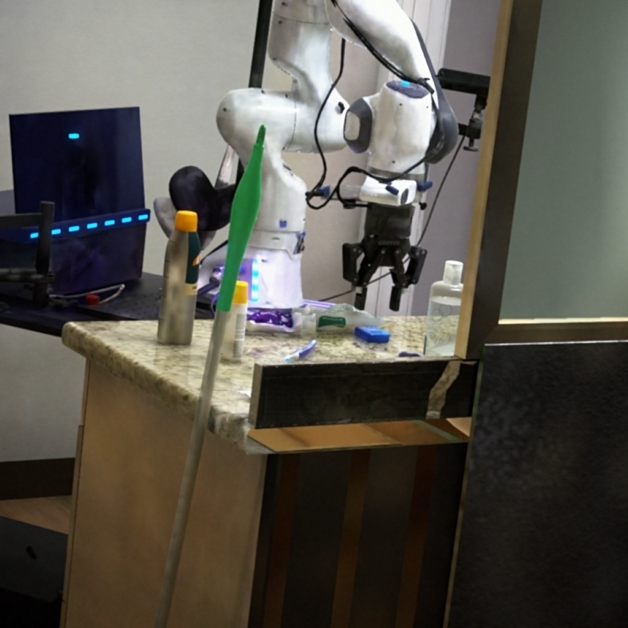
Depth comparison between the spot at (282, 563) and the blue floss box at (363, 333): which is farther? Reply in plain English. -> I think the blue floss box at (363, 333).
In this image, is the wooden furniture at (80, 446) over 2 meters away from the camera? Yes or no? -> Yes
The grey spray can at (176, 258) further away than the dark rectangular panel at (87, 194)? Yes or no? -> No
How far from the camera would you say the purple toothpaste tube at (275, 324) is? Round it. Reply in plain English. -> Maybe 2.8 meters.
need distance the grey spray can at (176, 258) to the dark rectangular panel at (87, 194)
Round it. Reply in plain English. -> ~0.9 meters
